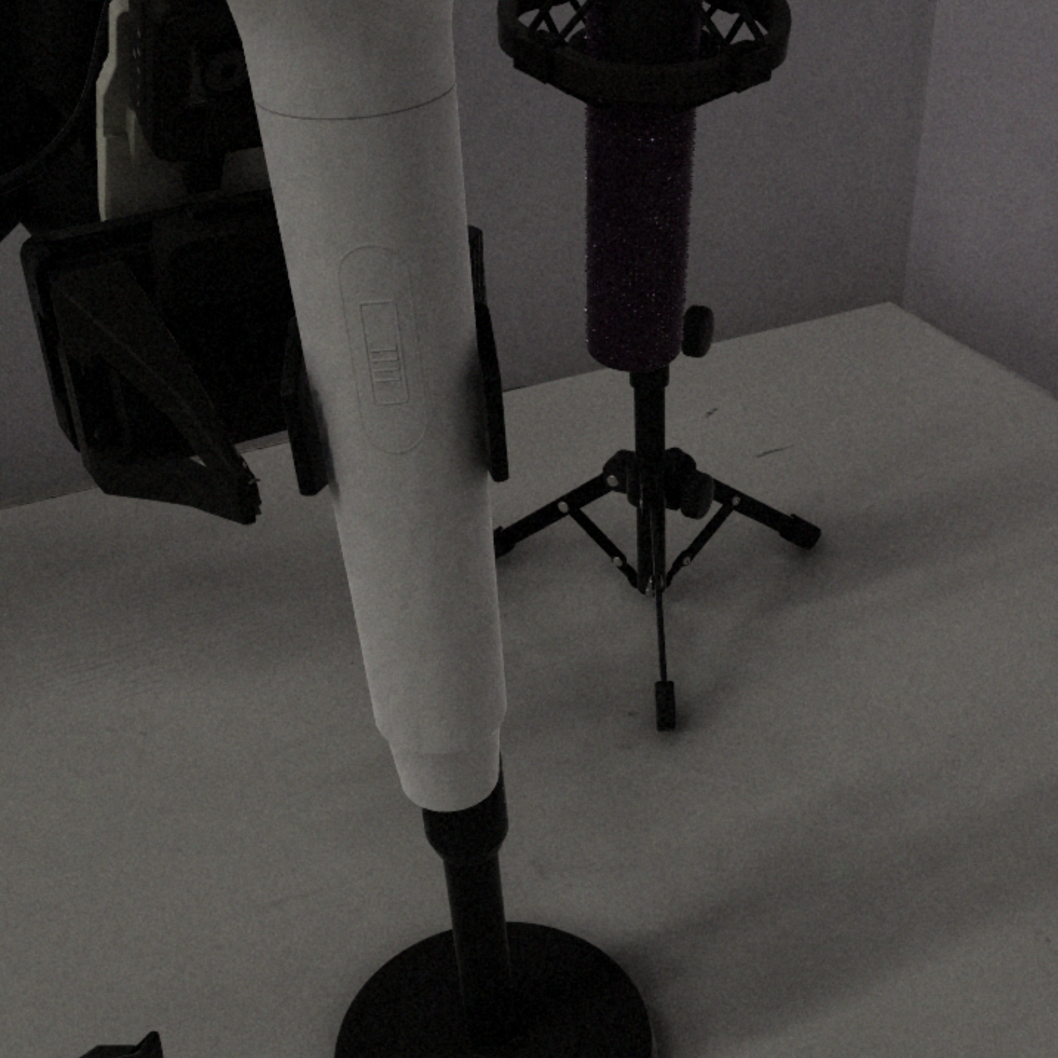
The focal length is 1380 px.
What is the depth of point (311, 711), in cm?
64.1
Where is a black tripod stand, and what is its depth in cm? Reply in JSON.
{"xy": [634, 27], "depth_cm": 43.2}
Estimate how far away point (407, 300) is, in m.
0.247
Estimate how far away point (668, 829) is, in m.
0.570
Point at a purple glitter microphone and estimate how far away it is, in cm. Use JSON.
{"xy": [646, 136], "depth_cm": 46.3}
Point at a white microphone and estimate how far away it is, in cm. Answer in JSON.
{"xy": [374, 364], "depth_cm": 25.3}
